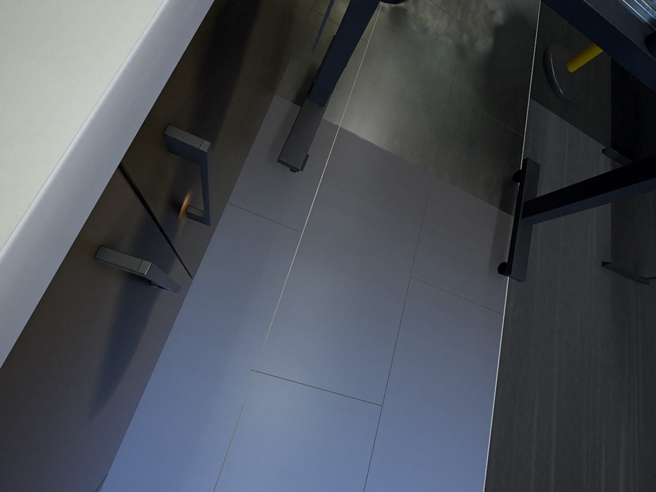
How far from the camera would you say the spot at pixel x=103, y=408 is?
=> 395 mm
How far from the camera would you say the spot at pixel x=197, y=59 is?
=> 239 mm
How far from the camera would you say the spot at pixel x=335, y=124 is?
=> 1200 mm
How far from the camera would you say the spot at pixel x=653, y=81 is?
=> 428 mm
How far from the camera would you say the spot at pixel x=178, y=119 is?
=> 251 mm
How far from the camera would you say the spot at pixel x=2, y=340 is?
=> 128 mm
